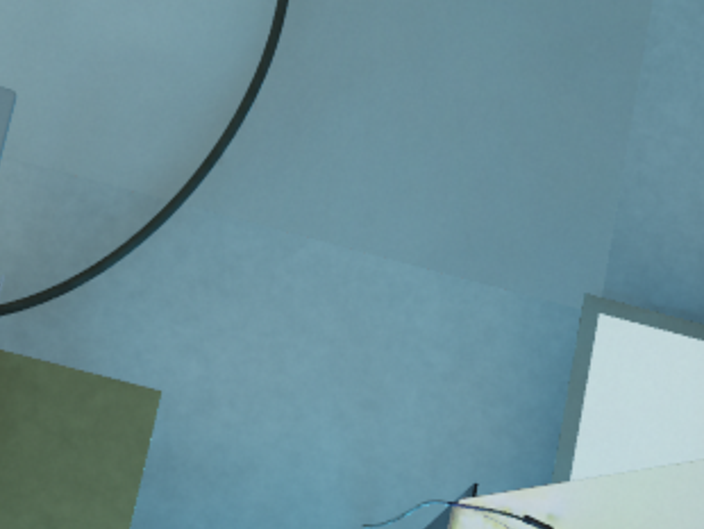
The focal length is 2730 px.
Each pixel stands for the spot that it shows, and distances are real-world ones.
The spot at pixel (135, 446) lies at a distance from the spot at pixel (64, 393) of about 0.12 m.
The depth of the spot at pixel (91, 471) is 3.74 m.
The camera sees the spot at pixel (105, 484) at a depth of 3.74 m.
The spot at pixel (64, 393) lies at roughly 3.77 m from the camera.
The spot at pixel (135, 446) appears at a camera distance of 3.77 m.
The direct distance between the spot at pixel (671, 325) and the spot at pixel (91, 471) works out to 1.28 m.
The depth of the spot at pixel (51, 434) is 3.75 m.
